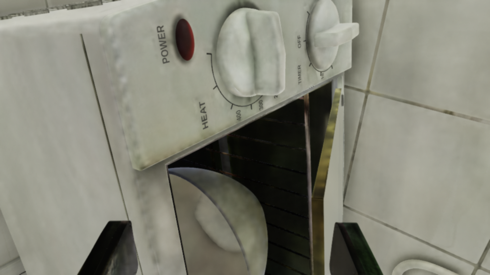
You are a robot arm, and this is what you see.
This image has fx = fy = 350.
[request] how far should the hand go to the side and up or down to be in front of pixel (250, 93)
(in centimetres) Answer in a sentence.
[reply] It needs 0.6 cm right and 3.4 cm up.
[request] left/right distance from the fingertips to pixel (390, 165)
(in centimetres) Answer in a sentence.
[reply] It's 12.2 cm right.
[request] How far apart sideways are the gripper tips and pixel (394, 195), and in what direction in centimetres? Tell me briefly.
[reply] Maybe 12.8 cm right.
[request] How far does the TCP still need to travel forward to reach the level of pixel (250, 93) in centimetres? Tell me briefly.
[reply] Roughly 5.1 cm.
[request] Distance the end effector must still advance to draw even with pixel (390, 165) in centimetres? Tell me briefly.
[reply] 14.6 cm ahead.
